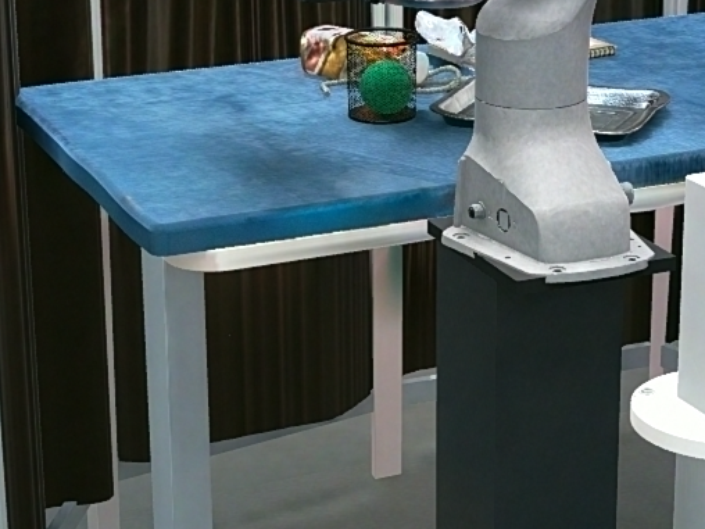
Operator: How far off is the spot at pixel 186,222 from whoever took this picture? [centimetres] Answer in JSON.
Robot: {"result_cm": 232}
Operator: Now determine: the white snack bag at pixel 457,38 or the spot at pixel 555,424, which is farther from the camera? Answer in JSON.
Robot: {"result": "white snack bag at pixel 457,38"}
Operator: Camera-to-black mesh pen cup at pixel 361,117 range? [centimetres] Answer in JSON.
Robot: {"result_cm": 267}
Operator: At what distance from the camera does the spot at pixel 512,211 appear? [centimetres] Answer in JSON.
Robot: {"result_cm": 216}
Operator: depth of the spot at pixel 197,207
[centimetres] Answer in JSON.
Robot: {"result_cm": 236}
Operator: What distance separates the black mesh pen cup at pixel 361,117 from the white snack bag at pixel 457,38? [centimetres] Answer in JSON.
Robot: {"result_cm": 27}
